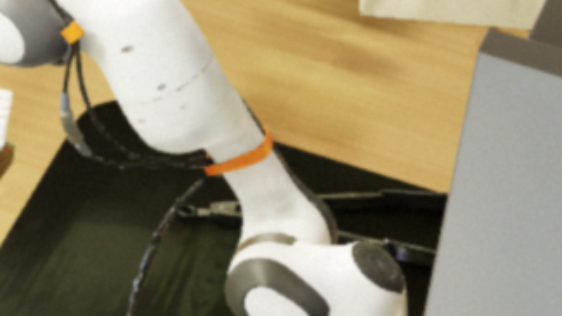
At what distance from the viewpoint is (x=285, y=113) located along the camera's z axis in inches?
245.07

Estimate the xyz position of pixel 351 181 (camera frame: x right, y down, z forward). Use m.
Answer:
(0.085, 0.028, 5.016)

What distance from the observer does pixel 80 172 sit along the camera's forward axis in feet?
16.274

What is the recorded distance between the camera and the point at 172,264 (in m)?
4.853

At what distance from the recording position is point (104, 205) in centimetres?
491.9

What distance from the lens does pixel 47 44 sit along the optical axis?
4.162 meters

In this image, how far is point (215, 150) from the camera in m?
4.335

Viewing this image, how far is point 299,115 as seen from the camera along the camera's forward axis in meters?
6.226

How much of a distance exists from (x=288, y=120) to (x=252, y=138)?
1.887 meters

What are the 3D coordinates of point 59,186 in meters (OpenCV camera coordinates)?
(-0.264, 0.034, 4.935)

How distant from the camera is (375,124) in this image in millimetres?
6234

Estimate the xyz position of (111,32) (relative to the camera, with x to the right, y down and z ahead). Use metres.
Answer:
(-0.170, -0.127, 4.163)

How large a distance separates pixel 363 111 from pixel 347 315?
198.0 cm

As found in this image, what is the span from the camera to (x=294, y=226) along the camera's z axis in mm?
4335
